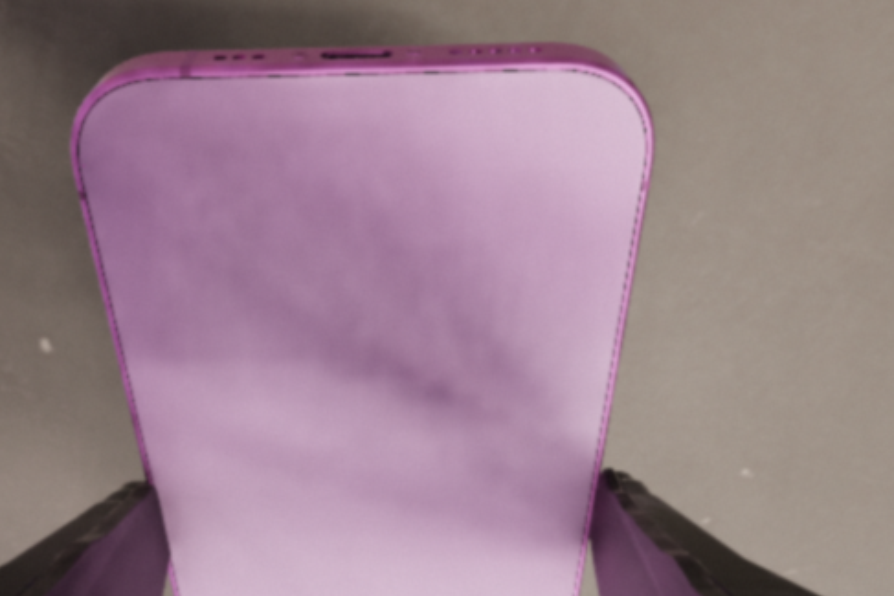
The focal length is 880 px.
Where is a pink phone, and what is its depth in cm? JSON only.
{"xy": [454, 386], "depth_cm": 12.6}
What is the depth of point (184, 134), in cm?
10.5
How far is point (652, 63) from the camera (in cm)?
16.5
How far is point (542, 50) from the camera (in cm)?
10.2
